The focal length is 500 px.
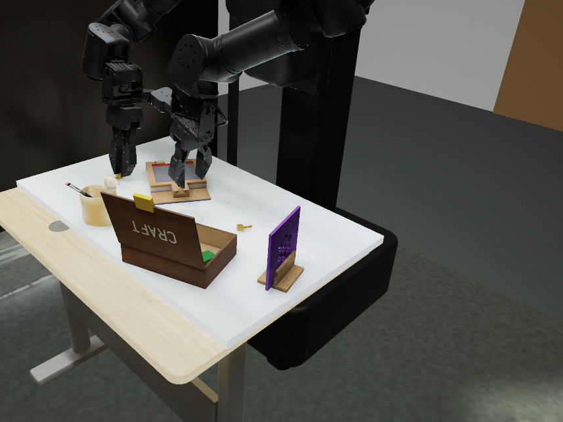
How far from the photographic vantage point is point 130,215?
35.57 inches

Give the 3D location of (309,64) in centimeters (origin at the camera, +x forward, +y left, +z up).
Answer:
(134.1, -7.6, 39.0)

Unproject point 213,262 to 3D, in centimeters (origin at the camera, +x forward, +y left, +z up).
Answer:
(95.8, 13.1, -9.8)

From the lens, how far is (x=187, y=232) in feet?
2.844

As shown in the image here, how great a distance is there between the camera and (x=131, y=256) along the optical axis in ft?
3.257

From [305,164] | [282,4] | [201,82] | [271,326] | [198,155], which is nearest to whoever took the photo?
[282,4]

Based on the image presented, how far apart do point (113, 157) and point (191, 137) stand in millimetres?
362

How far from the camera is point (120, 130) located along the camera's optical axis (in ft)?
4.222

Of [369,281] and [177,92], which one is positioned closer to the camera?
[177,92]

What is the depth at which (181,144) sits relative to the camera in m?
1.067

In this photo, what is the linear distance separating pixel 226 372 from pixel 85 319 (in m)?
0.619

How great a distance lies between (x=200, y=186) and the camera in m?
1.299

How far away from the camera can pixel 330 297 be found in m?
1.509

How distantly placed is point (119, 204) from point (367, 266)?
96.4 centimetres

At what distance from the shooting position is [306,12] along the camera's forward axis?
3.907 ft

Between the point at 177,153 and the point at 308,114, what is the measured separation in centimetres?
53.3

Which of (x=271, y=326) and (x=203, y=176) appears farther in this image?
(x=271, y=326)
